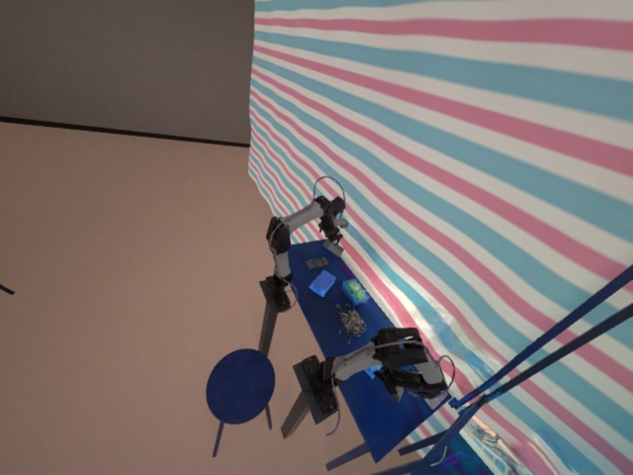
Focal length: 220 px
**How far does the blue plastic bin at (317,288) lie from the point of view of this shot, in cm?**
122.2 cm.

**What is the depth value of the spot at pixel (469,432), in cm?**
85.8 cm.

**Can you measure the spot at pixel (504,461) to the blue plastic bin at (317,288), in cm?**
97.5 cm.

